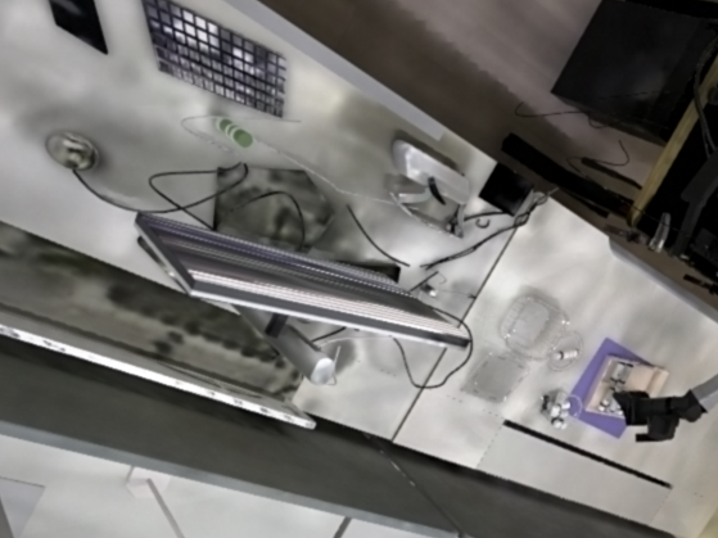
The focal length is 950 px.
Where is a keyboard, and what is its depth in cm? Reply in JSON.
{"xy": [231, 54], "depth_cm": 183.5}
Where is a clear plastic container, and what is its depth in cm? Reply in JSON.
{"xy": [547, 331], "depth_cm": 264.3}
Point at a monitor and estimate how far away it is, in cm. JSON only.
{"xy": [329, 286], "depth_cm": 182.6}
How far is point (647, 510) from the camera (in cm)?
334.9
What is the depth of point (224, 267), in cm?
164.8
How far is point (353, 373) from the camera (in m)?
2.361
